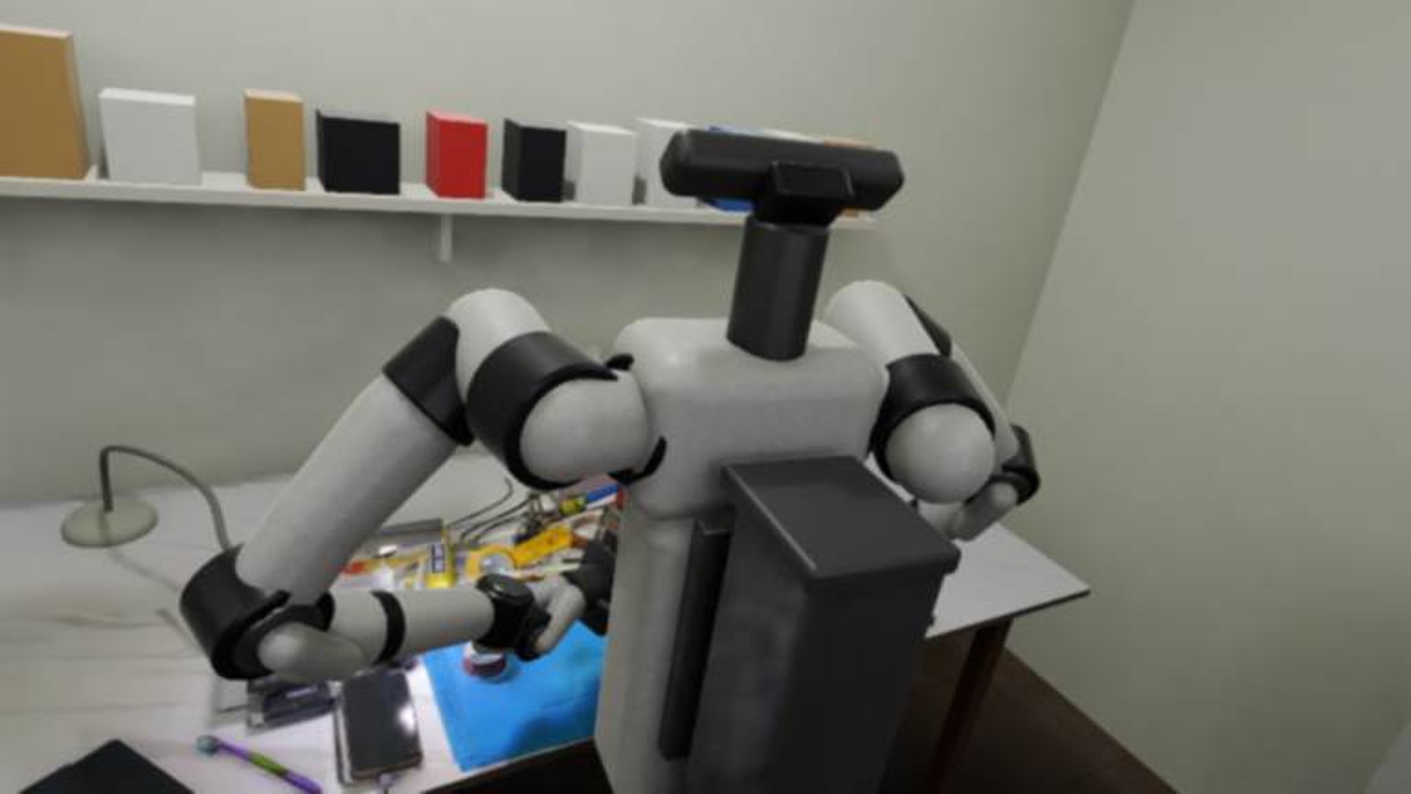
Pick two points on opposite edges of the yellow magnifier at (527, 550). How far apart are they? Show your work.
True size ≈ 14.9 cm
Edges: (472, 566), (571, 538)
Size in the image = √((571 - 472)² + (566 - 538)²) = 103 px
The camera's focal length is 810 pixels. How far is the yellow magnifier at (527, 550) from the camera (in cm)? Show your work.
Distance = focal length · true size / size in the image = 810 · 14.9 / 103 = 117.2 cm
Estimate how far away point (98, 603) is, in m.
1.070
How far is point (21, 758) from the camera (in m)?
0.852
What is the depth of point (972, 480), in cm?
59.9
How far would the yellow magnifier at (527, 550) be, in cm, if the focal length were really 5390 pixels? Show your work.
Distance = focal length · true size / size in the image = 5390 · 14.9 / 103 = 779.7 cm
